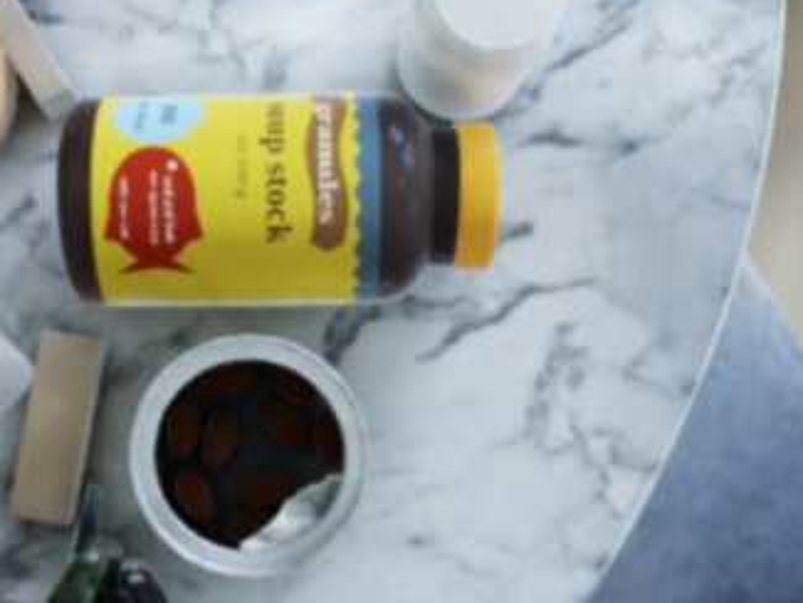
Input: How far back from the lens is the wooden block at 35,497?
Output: 0.47 meters
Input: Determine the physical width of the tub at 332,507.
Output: 0.09 meters
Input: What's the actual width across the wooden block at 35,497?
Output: 0.03 meters
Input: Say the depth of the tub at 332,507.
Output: 0.42 meters
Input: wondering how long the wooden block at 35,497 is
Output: 0.07 meters
